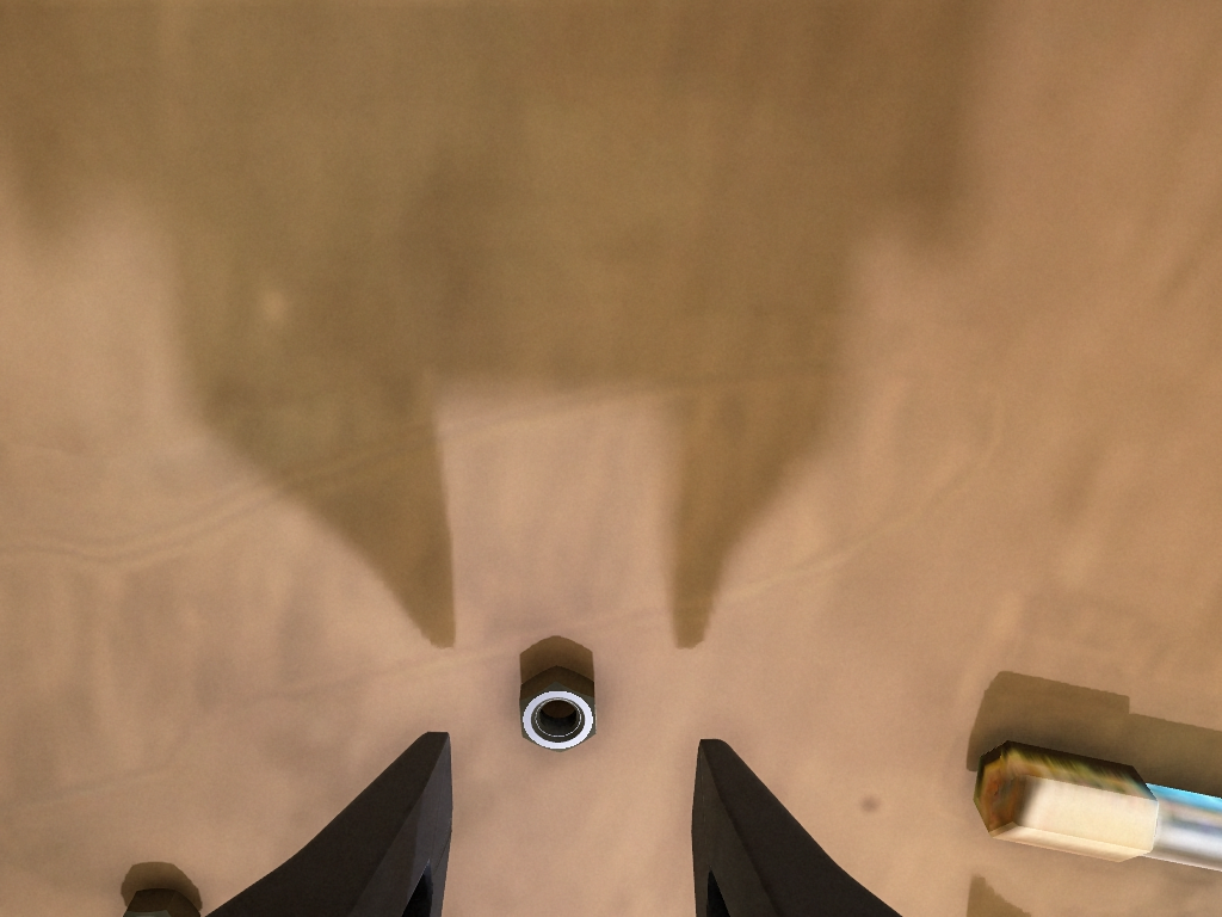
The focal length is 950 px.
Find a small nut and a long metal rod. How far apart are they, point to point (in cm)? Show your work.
Small nut: pixel (555, 736), depth ≈ 12.7 cm
Long metal rod: pixel (1037, 806), depth ≈ 12.5 cm
Offset in the image plane ≈ 6.4 cm
Depth offset = 12.7 - 12.5 = 0.2 cm
Total distance = sqrt(offset in the image plane^2 + depth offset^2) = sqrt(6.4^2 + 0.2^2) = 6.4 cm
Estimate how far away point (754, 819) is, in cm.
8.9
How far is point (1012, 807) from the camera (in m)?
0.12
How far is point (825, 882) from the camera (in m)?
0.08
